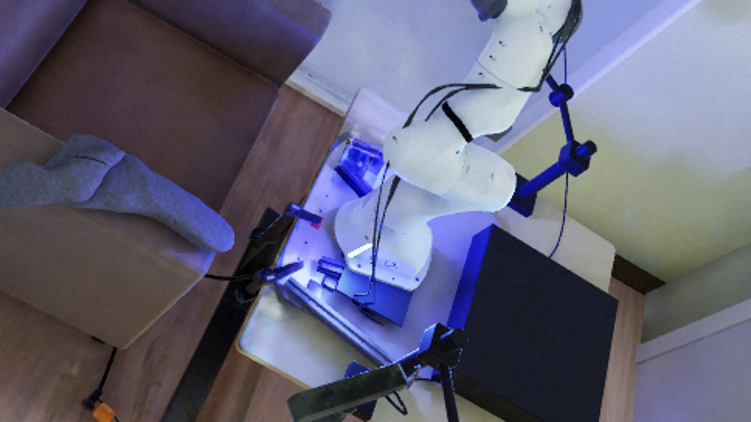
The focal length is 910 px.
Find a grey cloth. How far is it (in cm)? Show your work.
Pixel: (69, 180)
Edge pixels: (10, 163), (206, 205)
Apparent span = sqrt((206 - 10)^2 + (205 - 163)^2) = 200 px
Physical span ≈ 36.1 cm
Depth = focal length * physical span / apparent span = 910 * 36.1 / 200 = 164.3 cm
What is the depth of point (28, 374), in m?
2.15
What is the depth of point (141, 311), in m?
1.95
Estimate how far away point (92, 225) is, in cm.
171.2
